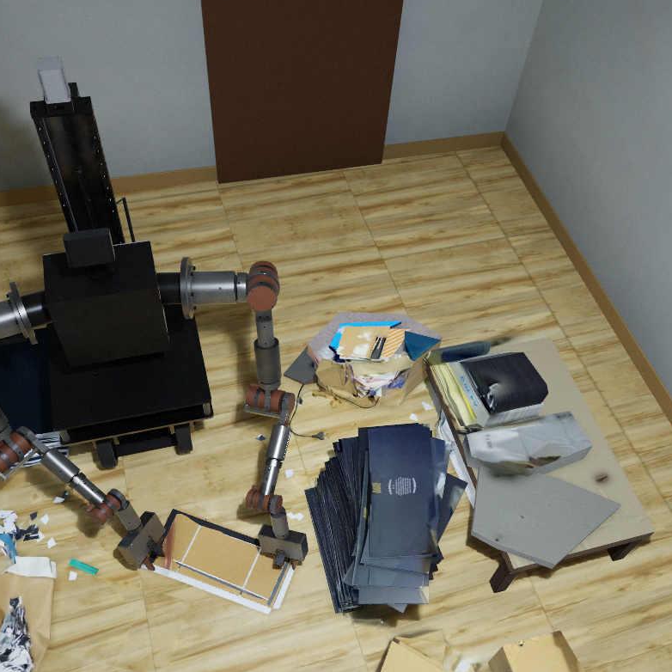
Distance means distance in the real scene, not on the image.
| direct distance the spot at 221,143–the spot at 634,207 | 5.7 ft |
| the spot at 330,378 depth | 8.5 ft |
| the spot at 634,207 distance to camera | 9.1 ft |
| d(the spot at 370,326, the spot at 186,571) | 3.5 ft |
